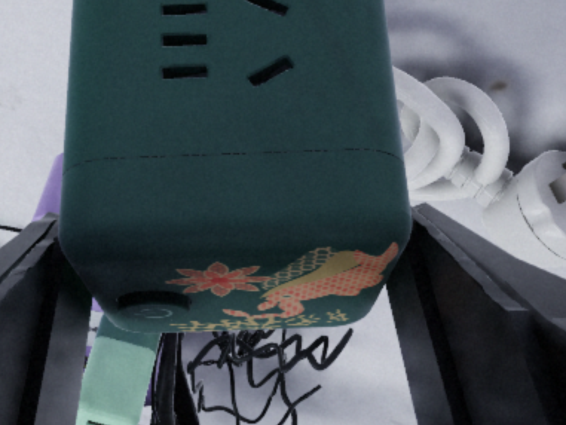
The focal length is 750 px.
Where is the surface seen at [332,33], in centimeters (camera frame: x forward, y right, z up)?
(12.7, 0.8, 3.0)

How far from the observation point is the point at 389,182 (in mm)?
119

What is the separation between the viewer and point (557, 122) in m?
0.221

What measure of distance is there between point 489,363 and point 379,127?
0.134 ft

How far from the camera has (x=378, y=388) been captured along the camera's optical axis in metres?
0.369

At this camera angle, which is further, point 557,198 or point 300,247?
point 557,198

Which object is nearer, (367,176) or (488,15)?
(367,176)

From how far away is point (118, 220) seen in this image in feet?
0.371

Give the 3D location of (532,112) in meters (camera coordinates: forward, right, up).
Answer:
(0.222, 0.072, 0.029)

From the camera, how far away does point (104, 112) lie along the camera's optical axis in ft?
0.394

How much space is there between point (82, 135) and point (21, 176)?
239mm

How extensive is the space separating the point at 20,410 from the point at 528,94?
0.544ft

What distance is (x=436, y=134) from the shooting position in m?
0.214

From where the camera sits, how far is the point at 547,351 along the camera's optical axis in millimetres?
90

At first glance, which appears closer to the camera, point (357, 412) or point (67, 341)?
point (67, 341)

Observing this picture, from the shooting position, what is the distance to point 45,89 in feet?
0.950

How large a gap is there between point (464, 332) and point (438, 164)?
0.364 ft
